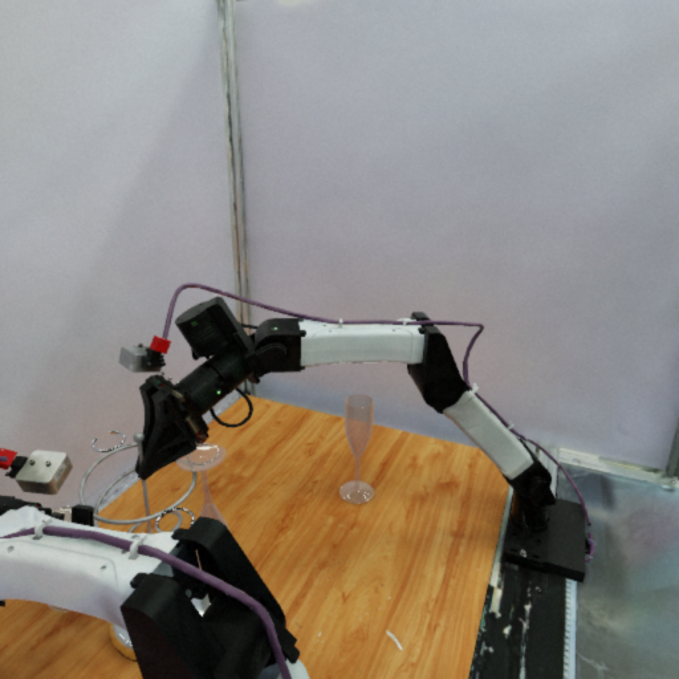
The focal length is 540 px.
estimated depth of the clear champagne flute located at x=354, y=495:
106.8 cm.
nearer of point x=455, y=341 and the silver wine glass rack located at x=170, y=509:
The silver wine glass rack located at x=170, y=509.
depth at point x=317, y=301:
134.8 cm.
farther target (point x=375, y=122, point x=609, y=606):
Point x=375, y=122.
closest to lens, point x=121, y=357 or point x=341, y=25:
Point x=121, y=357.
